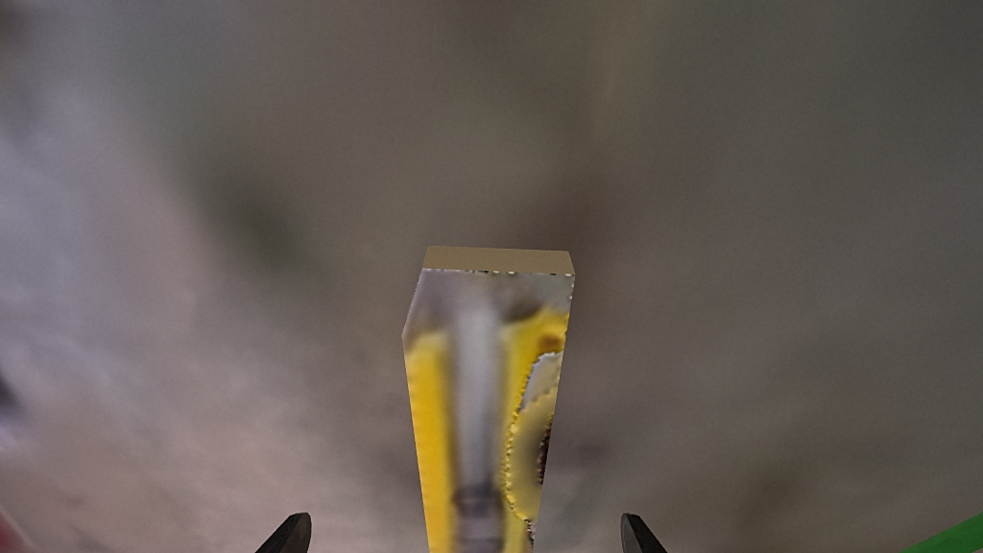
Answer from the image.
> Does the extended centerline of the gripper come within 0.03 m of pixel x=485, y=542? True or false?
false
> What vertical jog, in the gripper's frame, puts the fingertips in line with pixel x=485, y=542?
down by 0.054 m
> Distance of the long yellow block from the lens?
0.121 m
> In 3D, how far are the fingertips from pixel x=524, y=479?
0.044 m
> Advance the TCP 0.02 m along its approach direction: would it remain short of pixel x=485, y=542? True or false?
true
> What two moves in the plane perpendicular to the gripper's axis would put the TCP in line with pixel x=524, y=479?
right by 0.014 m / down by 0.024 m
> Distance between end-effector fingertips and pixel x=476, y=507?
0.051 m
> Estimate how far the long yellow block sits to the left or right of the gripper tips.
right by 0.008 m
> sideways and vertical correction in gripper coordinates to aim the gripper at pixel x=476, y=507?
right by 0.001 m / down by 0.036 m
